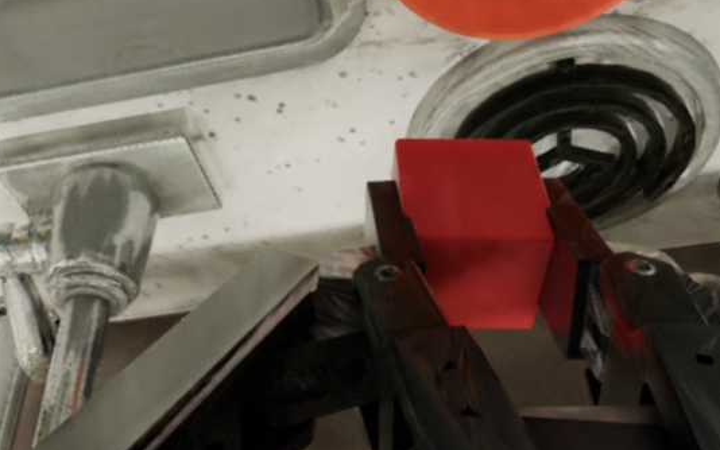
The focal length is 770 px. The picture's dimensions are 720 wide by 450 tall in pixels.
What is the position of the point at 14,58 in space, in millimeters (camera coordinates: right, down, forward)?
(-150, -72, 320)

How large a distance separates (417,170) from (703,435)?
0.083 metres

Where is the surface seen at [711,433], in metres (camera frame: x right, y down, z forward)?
(0.039, 0.023, 0.091)

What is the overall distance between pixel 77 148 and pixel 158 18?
0.066m

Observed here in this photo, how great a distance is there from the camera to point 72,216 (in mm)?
305

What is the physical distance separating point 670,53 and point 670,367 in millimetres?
231

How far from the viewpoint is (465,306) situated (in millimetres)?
165

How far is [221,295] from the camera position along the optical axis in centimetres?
11.4

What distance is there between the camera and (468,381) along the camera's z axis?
98mm

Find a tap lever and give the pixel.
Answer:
[34,319]

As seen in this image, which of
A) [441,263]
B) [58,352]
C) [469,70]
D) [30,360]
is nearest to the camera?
[441,263]

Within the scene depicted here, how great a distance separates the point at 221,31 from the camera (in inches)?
12.00

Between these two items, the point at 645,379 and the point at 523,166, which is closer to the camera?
the point at 645,379

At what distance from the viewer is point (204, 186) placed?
339 mm

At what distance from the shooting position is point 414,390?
9.6 centimetres

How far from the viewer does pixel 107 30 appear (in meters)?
0.319

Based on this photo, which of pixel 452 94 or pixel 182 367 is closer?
pixel 182 367
